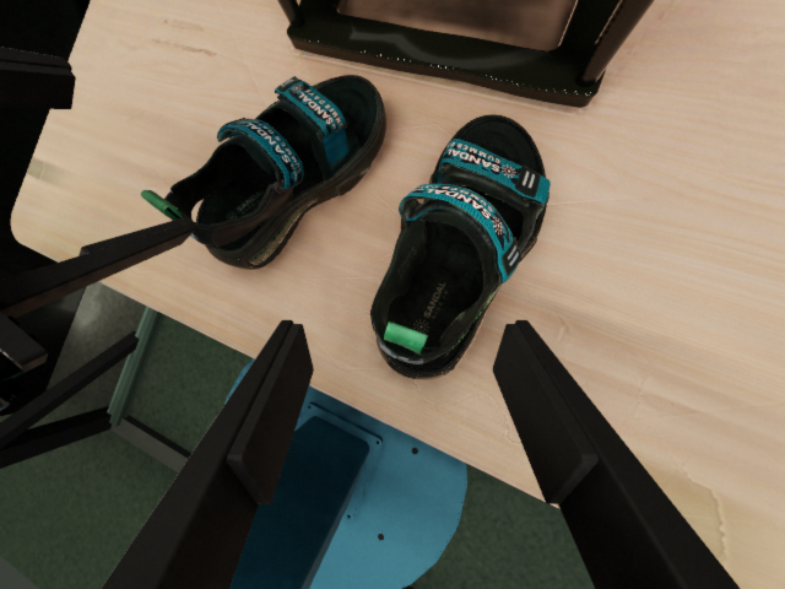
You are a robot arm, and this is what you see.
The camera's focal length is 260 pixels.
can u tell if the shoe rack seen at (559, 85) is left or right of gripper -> right
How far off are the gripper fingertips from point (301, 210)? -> roughly 182 mm
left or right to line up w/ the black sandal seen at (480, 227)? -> right
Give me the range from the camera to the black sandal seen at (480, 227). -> roughly 124 mm
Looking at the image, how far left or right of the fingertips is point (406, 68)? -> 8 mm to the right
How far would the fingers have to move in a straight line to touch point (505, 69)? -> roughly 236 mm
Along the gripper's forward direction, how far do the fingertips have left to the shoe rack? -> roughly 179 mm
